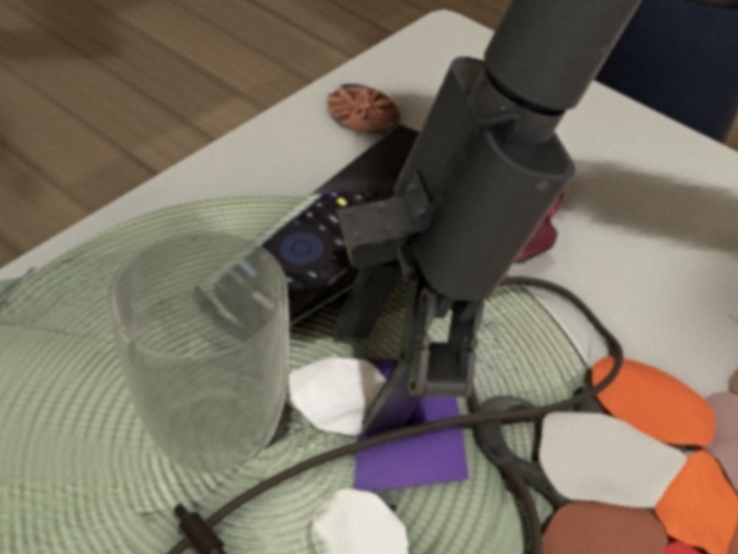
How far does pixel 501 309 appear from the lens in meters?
0.568

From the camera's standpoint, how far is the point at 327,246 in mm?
568

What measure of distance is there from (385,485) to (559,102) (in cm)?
23.0

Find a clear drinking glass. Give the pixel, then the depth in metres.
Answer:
[191,398], 0.412 metres

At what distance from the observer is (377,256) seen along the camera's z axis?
16.59 inches

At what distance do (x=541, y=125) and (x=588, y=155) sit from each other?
337mm

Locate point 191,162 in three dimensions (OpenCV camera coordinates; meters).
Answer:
(-0.131, -0.087, 0.657)

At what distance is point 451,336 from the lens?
0.447 meters

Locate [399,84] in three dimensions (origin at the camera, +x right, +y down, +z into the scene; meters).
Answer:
(0.029, -0.167, 0.743)

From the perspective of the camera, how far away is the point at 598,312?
572 mm

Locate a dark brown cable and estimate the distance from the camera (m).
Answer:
(191, 528), 0.441 m

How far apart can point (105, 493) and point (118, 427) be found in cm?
4.1

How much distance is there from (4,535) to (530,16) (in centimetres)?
35.7

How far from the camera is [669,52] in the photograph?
814mm

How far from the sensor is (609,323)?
56.5 centimetres

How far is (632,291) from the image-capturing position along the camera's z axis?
0.587m

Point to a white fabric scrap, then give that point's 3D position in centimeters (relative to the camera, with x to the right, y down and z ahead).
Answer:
(327, 386), at (-2.3, 6.4, 50.9)
